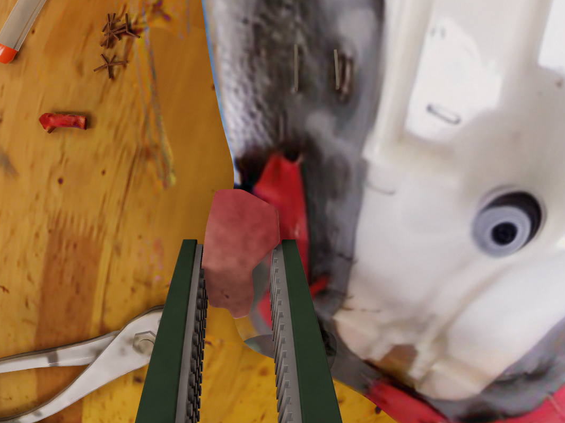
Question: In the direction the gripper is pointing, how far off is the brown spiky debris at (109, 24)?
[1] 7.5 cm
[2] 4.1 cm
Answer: 1

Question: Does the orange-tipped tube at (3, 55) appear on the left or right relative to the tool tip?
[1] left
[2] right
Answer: 1

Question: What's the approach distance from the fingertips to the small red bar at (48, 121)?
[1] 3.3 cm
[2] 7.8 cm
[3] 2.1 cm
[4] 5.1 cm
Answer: 4

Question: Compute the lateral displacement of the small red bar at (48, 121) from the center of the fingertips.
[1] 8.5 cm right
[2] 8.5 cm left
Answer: 2

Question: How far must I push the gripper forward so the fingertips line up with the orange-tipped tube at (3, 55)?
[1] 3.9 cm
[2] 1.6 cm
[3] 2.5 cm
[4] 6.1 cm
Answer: 4

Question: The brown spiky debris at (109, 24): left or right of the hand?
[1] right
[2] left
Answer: 2

